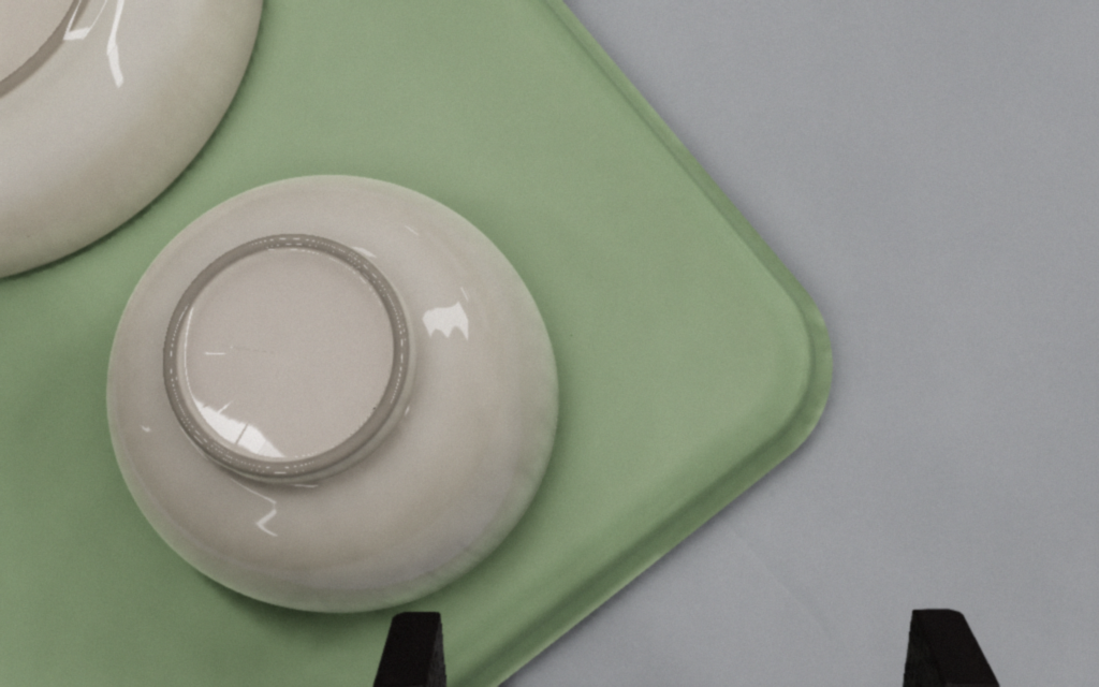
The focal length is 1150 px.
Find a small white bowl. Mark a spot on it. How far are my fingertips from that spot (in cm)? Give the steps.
Where the fingertips would meet: pixel (674, 663), depth ≈ 17.7 cm
Small white bowl: pixel (390, 400), depth ≈ 24.7 cm
Forward = object depth - fingertip depth = 24.7 - 17.7 = 7.0 cm
Right of the fingertips ≈ -5.3 cm
Down from the fingertips ≈ -3.7 cm
Straight-line distance = √(forward² + right² + down²) = √(7.0² + (-5.3)² + (-3.7)²) = 9.5 cm
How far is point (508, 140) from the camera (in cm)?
32.8
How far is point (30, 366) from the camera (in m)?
0.321
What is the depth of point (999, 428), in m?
0.319
